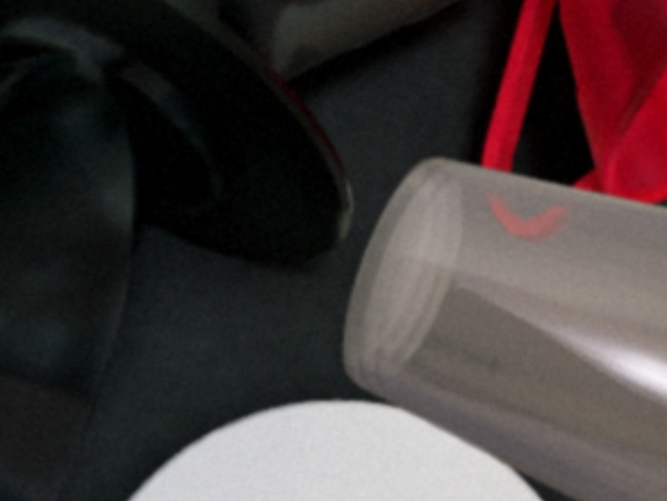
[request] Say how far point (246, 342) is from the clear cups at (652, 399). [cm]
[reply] about 8.1 cm
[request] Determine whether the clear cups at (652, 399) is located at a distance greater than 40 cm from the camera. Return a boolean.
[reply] false
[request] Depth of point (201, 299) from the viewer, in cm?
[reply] about 22.6 cm
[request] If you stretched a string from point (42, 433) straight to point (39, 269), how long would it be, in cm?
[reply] about 2.9 cm
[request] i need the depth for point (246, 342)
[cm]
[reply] about 22.2 cm
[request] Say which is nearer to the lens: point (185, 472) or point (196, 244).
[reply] point (185, 472)
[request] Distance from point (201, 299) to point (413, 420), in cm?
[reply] about 4.9 cm
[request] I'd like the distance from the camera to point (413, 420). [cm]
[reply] about 20.2 cm
